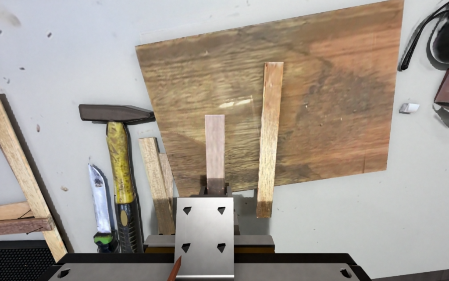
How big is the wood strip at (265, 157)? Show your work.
Actual size ≈ 19.9 cm
Endpoints: (261, 217), (273, 61)
Size in the image = √((273 - 261)² + (217 - 61)²) = 156 px
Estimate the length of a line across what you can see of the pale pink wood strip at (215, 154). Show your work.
Actual size ≈ 1.9 cm
Endpoints: (206, 154), (224, 154)
Size in the image = 224 - 206 = 18 px
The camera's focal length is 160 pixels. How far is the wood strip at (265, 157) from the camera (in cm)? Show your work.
Distance from the camera = focal length × actual size / size in the image = 160 × 19.9 / 156 = 20.4 cm
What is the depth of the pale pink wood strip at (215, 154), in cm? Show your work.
Distance from the camera = focal length × actual size / size in the image = 160 × 1.9 / 18 = 16.9 cm
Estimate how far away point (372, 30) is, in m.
0.170
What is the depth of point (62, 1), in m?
0.182
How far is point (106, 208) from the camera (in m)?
0.241
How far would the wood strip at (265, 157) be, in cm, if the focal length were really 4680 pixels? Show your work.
Distance from the camera = focal length × actual size / size in the image = 4680 × 19.9 / 156 = 597.0 cm
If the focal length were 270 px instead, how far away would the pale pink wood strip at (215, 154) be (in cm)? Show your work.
Distance from the camera = focal length × actual size / size in the image = 270 × 1.9 / 18 = 28.5 cm
